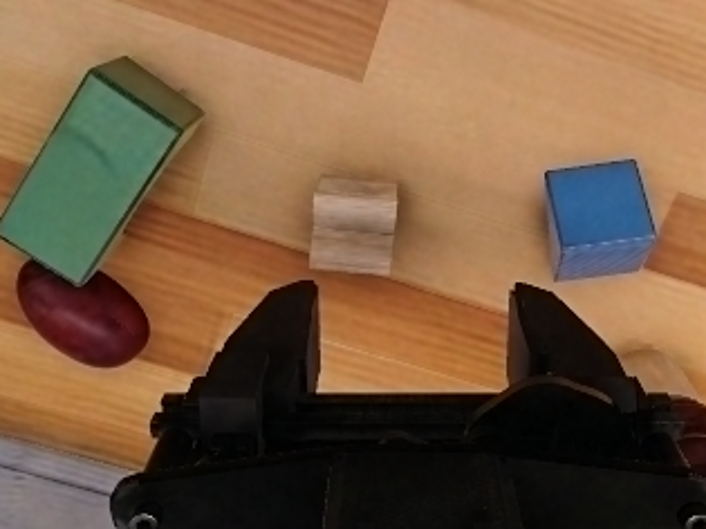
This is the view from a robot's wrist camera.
Could you estimate how far the dark red egg at pixel column 68, row 317 is from the camera?
=> The distance between the lens and the dark red egg at pixel column 68, row 317 is 249 mm.
From where this photo was taken, how far away is the beige cross-shaped block at pixel column 361, row 216?
=> The camera sees the beige cross-shaped block at pixel column 361, row 216 at a depth of 219 mm.
How far back from the lens is the green arch block at pixel column 146, row 113?
=> In camera coordinates, the green arch block at pixel column 146, row 113 has a depth of 206 mm.
Which is at a greater distance from the camera, pixel column 698, row 485 or pixel column 88, row 440?
=> Between pixel column 698, row 485 and pixel column 88, row 440, the more distant from the lens is pixel column 88, row 440.
What's the as-the-crow-flies distance from the green arch block at pixel column 146, row 113 to the beige cross-shaped block at pixel column 361, row 216?
=> The direct distance between the green arch block at pixel column 146, row 113 and the beige cross-shaped block at pixel column 361, row 216 works out to 66 mm.
Which one's further back, pixel column 451, row 451 or pixel column 283, row 99?
=> Looking at pixel column 451, row 451 and pixel column 283, row 99, the one further back is pixel column 283, row 99.
Depth reading at pixel column 149, row 79?
=> The depth of pixel column 149, row 79 is 223 mm.
Tell me the distance between the camera and pixel column 162, row 487.
=> Seen from the camera, pixel column 162, row 487 lies at a depth of 124 mm.
